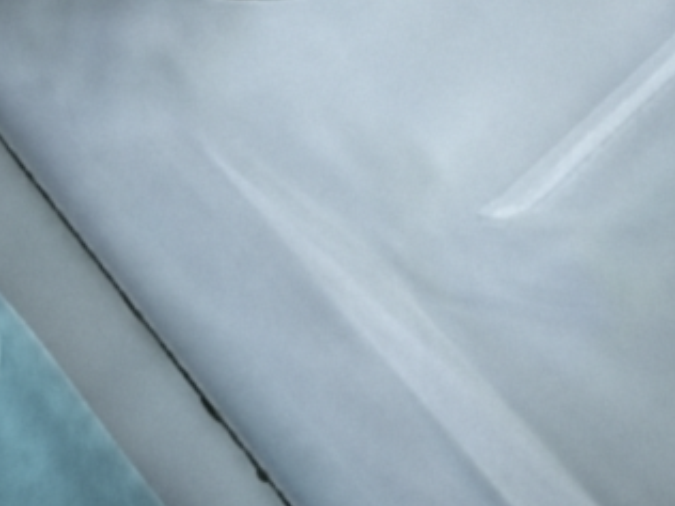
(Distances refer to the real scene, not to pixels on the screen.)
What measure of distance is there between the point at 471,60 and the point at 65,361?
0.207 metres

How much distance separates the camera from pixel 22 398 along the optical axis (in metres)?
0.769

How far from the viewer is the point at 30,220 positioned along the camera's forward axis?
3.158 ft

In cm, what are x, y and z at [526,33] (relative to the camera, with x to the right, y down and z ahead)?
(6.6, -7.6, 106.2)

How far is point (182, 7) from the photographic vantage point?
0.975 m

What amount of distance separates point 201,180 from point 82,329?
5.8cm

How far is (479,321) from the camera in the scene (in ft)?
3.475

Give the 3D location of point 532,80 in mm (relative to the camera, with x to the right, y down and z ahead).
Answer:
(69, -61, 1075)

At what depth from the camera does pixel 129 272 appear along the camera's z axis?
911 mm

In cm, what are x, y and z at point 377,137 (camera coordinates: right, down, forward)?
(1.4, -4.0, 105.1)

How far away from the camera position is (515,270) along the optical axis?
1079 mm

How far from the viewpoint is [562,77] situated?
1079 millimetres

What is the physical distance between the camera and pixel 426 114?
3.477 ft

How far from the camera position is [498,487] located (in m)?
0.837
